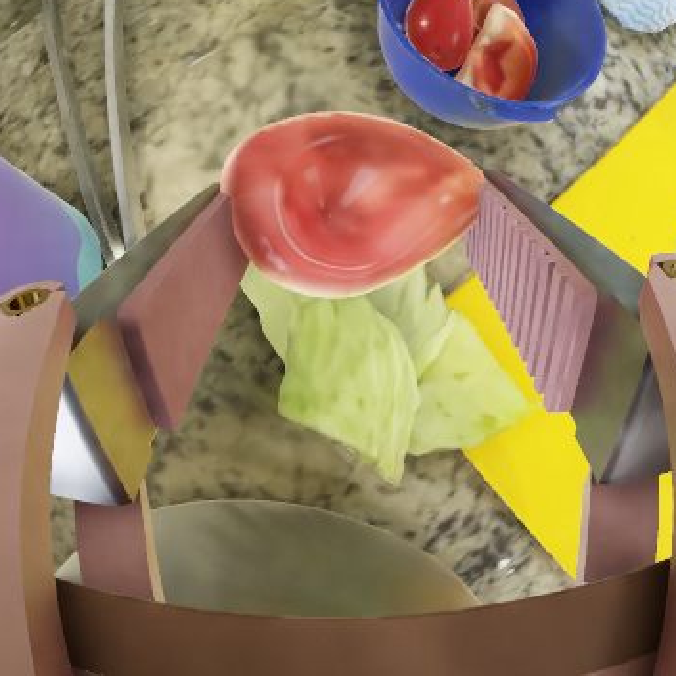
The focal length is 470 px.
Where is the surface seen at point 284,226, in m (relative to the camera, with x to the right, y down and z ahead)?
(-0.011, -0.021, 0.089)

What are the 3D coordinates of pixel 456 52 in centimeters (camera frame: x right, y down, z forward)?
(5.7, -13.5, 18.8)

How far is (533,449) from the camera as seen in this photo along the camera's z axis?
216 mm

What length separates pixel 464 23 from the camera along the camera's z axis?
18.2 centimetres

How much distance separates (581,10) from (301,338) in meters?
0.203

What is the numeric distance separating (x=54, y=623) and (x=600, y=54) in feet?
0.770

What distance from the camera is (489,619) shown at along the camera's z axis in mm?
20

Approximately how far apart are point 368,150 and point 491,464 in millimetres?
177

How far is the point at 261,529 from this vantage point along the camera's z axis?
168mm

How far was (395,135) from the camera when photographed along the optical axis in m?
0.086

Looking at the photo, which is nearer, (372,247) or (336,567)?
(372,247)

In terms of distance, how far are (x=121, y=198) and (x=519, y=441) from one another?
0.717ft

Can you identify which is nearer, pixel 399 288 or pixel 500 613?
pixel 500 613

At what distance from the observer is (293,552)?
0.504ft

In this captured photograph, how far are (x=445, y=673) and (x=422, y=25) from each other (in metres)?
0.241

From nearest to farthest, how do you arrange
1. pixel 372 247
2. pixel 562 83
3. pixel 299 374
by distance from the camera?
pixel 372 247 < pixel 299 374 < pixel 562 83

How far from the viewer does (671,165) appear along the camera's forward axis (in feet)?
0.698

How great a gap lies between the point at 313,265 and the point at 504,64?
0.564ft

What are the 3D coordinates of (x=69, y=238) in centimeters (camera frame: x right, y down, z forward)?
(-11.1, -3.6, 16.7)

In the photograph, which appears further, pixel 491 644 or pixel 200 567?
pixel 200 567

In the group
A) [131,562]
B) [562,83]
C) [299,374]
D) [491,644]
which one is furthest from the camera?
[562,83]

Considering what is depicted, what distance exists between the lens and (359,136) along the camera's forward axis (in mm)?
86

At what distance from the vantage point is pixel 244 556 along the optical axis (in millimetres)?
145
